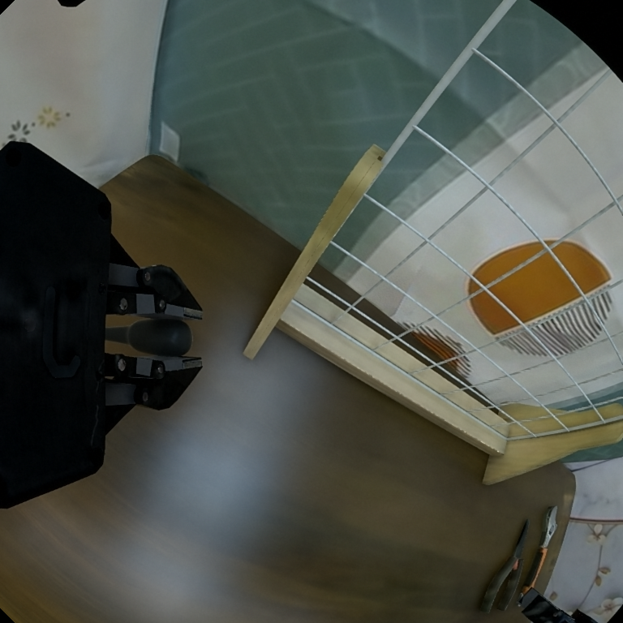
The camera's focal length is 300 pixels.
the light wooden rack stand at <286, 312> depth value (centimeters)	27.5
estimated depth of point <491, 436> (centimeters)	30.9
3D dist the light wooden rack stand at <286, 312> to the white wire grid at <427, 104> (centimeters)	21.1
sensor-to-point <553, 432> distance (centimeters)	25.1
the white wire grid at <427, 104> z-depth (centimeters)	10.0
point <302, 328> / point <96, 383> distance (centimeters)	21.6
lens-to-dark grey screwdriver at <175, 340> distance (centimeters)	14.4
